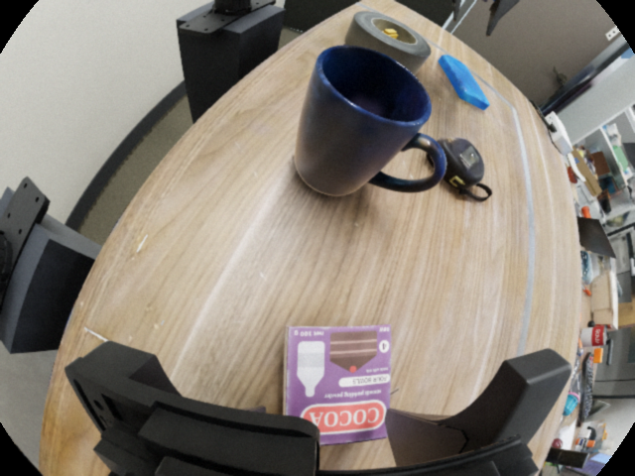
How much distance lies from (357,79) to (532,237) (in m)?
0.357

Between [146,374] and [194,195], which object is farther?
[194,195]

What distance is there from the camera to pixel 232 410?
0.034m

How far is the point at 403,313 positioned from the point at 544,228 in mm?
355

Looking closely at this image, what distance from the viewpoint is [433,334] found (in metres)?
0.211

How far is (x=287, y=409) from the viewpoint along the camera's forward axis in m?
0.136

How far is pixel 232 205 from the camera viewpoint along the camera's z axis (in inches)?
7.87

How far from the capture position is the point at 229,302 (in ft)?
0.583

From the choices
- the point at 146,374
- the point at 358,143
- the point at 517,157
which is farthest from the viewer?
the point at 517,157

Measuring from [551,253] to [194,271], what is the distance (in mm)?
524

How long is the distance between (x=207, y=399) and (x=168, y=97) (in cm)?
149.2

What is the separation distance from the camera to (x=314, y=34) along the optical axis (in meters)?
0.308

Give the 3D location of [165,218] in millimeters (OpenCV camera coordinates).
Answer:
(-125, -16, 182)

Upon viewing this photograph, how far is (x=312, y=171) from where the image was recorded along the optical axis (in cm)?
19.2

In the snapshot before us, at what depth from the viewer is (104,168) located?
35.02 inches

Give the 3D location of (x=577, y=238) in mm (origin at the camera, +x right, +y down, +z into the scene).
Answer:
(623, 1, 374)

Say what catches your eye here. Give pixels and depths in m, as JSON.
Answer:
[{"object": "dark blue cup", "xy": [337, 109], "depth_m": 0.127}, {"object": "black tape measure", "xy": [458, 165], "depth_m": 0.237}, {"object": "blue block", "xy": [464, 91], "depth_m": 0.335}]

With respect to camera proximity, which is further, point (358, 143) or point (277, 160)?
point (277, 160)
